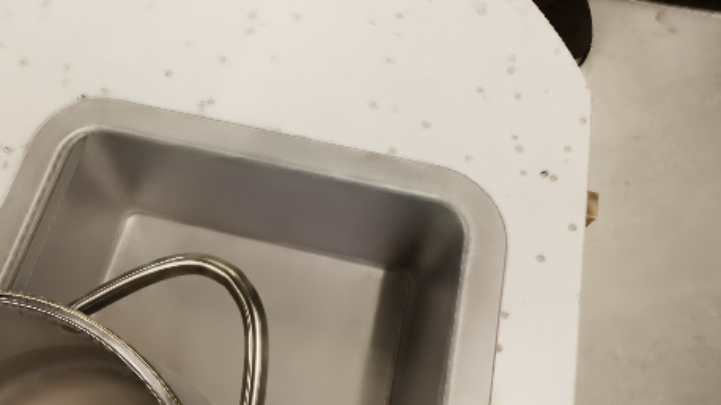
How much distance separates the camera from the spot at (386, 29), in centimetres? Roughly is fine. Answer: It's 26 centimetres away.
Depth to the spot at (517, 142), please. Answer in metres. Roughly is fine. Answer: I'd say 0.25 metres.
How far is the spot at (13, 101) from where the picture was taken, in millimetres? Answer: 230 millimetres from the camera.
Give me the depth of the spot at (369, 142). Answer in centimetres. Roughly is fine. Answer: I'd estimate 24 centimetres.
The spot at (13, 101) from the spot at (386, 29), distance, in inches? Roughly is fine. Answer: ~6 inches
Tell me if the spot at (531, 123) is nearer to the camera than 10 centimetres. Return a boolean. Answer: false
